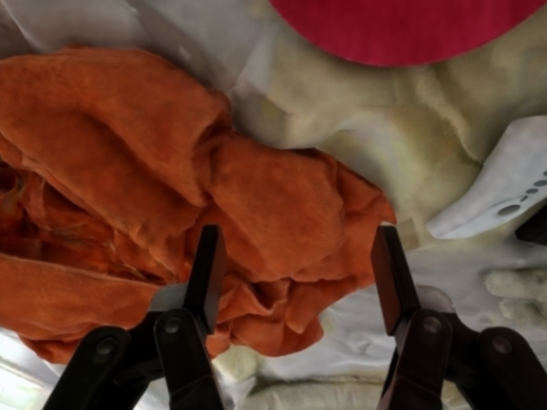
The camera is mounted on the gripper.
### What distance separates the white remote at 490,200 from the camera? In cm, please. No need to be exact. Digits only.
23

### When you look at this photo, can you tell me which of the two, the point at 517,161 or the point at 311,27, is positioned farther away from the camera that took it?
point at 517,161

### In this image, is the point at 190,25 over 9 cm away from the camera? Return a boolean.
True

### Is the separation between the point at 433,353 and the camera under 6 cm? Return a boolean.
False

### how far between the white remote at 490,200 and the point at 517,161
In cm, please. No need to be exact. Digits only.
4

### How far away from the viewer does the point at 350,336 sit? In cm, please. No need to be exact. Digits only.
55

